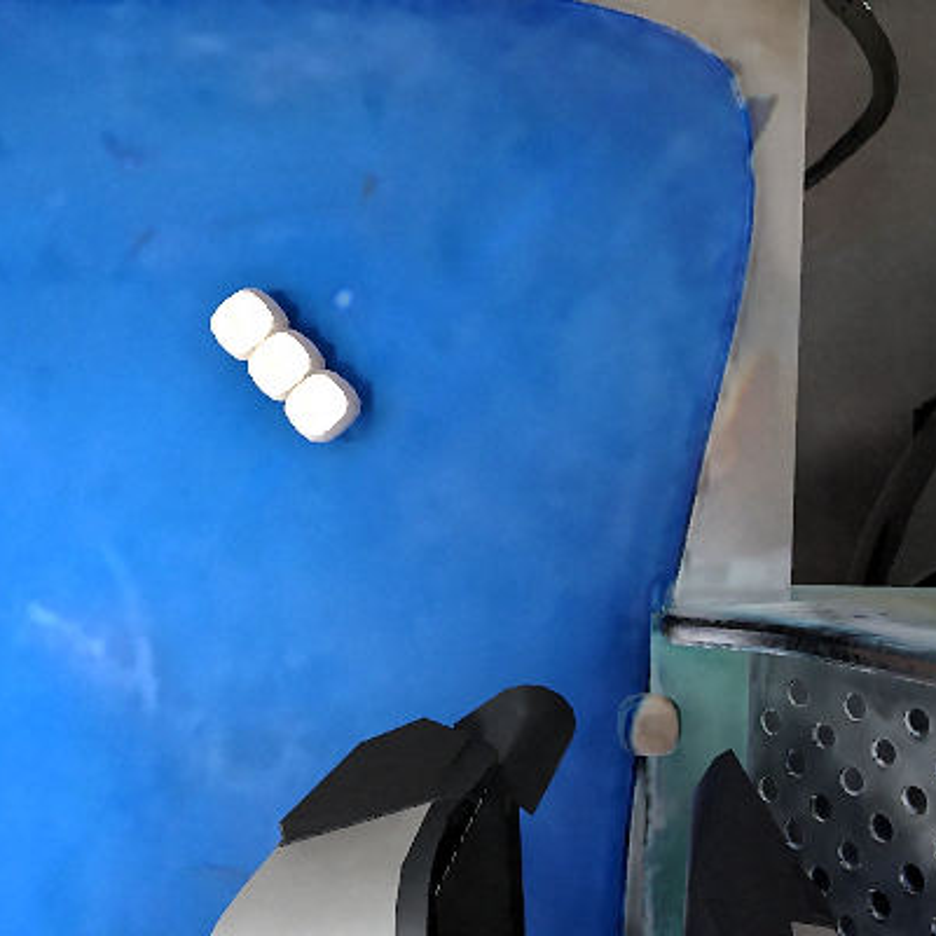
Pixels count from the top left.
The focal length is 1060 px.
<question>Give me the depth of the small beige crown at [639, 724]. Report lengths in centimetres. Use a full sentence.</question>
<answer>The depth of the small beige crown at [639, 724] is 15.8 cm.</answer>
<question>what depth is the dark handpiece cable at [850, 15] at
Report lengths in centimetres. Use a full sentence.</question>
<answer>The dark handpiece cable at [850, 15] appears at a camera distance of 16.3 cm.</answer>
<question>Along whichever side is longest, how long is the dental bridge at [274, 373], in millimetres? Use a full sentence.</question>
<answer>The actual length of the dental bridge at [274, 373] is close to 25 mm.</answer>
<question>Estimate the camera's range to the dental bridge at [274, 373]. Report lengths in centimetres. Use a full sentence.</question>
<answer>The camera sees the dental bridge at [274, 373] at a depth of 15.7 cm.</answer>
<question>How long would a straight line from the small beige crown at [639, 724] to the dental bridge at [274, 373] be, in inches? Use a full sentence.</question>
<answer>Measured in 3D, the distance from the small beige crown at [639, 724] to the dental bridge at [274, 373] is 3.0 in.</answer>
